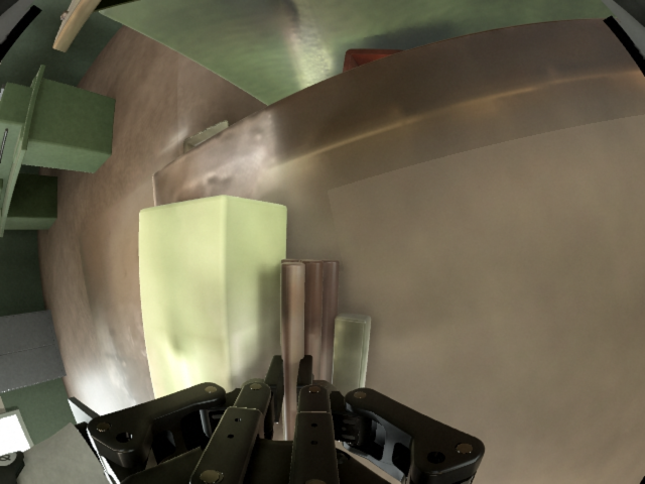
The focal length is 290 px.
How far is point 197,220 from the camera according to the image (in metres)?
0.14

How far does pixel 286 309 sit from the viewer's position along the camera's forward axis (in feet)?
0.46

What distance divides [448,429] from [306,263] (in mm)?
105

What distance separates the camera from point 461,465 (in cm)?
5.8

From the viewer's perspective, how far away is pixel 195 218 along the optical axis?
13.5 cm

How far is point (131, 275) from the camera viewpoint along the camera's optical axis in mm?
1453

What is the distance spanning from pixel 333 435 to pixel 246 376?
0.08 m

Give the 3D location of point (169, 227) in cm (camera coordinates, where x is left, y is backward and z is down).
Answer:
(8.4, -14.4, -0.8)

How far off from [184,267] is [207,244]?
0.02 metres

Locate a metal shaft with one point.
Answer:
(333, 285)

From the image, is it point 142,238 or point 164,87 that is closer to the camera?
point 142,238

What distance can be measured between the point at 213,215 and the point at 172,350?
0.285 ft

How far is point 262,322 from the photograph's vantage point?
159mm

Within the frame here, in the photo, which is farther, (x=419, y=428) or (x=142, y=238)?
(x=142, y=238)

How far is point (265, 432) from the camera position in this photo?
104 mm

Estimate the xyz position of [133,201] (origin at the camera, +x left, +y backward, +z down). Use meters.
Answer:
(1.100, -1.432, -0.238)

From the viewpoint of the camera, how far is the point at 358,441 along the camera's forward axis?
9.7 cm

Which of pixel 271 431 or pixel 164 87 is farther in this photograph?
pixel 164 87
